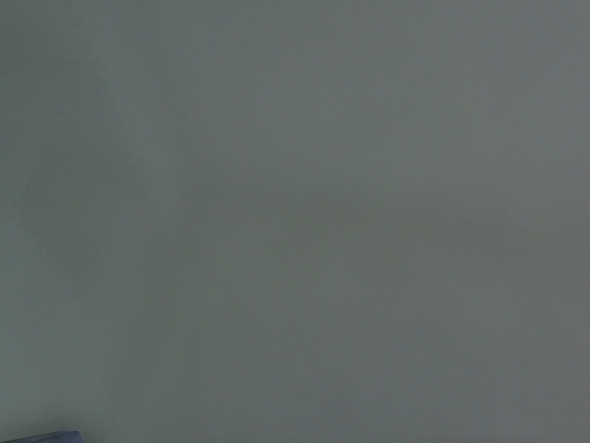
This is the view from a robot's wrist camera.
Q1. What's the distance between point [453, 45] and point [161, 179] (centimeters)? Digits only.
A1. 7.6

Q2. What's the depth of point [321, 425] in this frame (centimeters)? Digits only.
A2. 9.4

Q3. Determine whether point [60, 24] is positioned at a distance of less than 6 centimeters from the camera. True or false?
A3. False.

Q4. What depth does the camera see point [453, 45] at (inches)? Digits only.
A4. 5.5

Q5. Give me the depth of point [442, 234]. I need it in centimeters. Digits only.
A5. 11.2

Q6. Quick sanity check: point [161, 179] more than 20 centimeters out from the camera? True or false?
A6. False.

